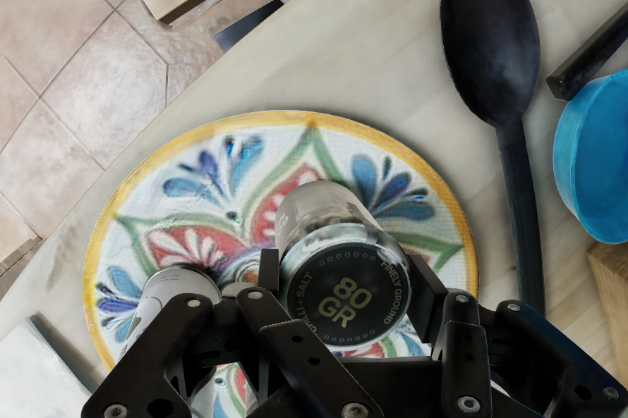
- In this wrist-cam shot, is the folded paper towel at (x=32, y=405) on the left or the right side of the fingers?
- left
- How far above or below the gripper's pointing line does the light blue bowl at (x=590, y=134) sit in the in-hand camera? I need it in m. A rough figure will do.
- up 0.06 m
- how far to the metal serving spoon at (x=626, y=16) from the fingertips
I need it in m. A rough figure will do.
- 0.26 m
- What forward distance along the tool axis separates the fingertips from the black spoon at (x=485, y=33)? I need it in m. A rough figure will do.
- 0.07 m
